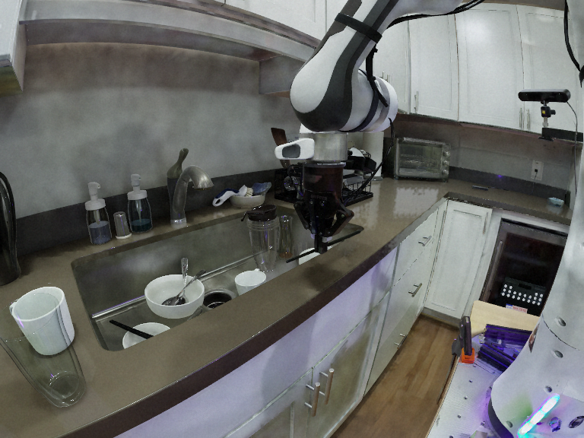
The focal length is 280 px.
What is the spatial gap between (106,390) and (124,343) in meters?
0.239

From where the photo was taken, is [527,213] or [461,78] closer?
[527,213]

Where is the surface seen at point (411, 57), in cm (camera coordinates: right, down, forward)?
(74.5, -100.5, 141.4)

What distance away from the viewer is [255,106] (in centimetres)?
106.6

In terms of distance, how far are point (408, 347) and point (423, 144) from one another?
1286 mm

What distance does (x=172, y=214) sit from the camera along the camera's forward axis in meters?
0.789

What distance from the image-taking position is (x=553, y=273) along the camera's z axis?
1.075 meters

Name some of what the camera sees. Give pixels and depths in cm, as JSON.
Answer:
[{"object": "cabinet door", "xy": [501, 38], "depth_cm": 116.8}, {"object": "glass", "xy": [37, 338], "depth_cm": 15.9}, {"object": "toaster oven", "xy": [404, 157], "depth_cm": 164.7}]

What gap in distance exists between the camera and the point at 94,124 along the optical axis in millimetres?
622

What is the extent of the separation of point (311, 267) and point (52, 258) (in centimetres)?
65.2

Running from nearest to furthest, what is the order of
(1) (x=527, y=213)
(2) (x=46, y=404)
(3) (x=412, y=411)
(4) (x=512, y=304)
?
(2) (x=46, y=404) → (3) (x=412, y=411) → (1) (x=527, y=213) → (4) (x=512, y=304)

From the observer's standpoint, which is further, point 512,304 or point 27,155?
point 512,304

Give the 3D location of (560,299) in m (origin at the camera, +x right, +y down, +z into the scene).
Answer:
(0.290, 0.087, 0.190)

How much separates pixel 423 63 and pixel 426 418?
6.542 feet

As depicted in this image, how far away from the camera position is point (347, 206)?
3.333 ft

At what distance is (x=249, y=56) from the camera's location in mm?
935

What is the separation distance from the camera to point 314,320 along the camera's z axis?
0.497 m

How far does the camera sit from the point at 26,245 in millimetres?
518
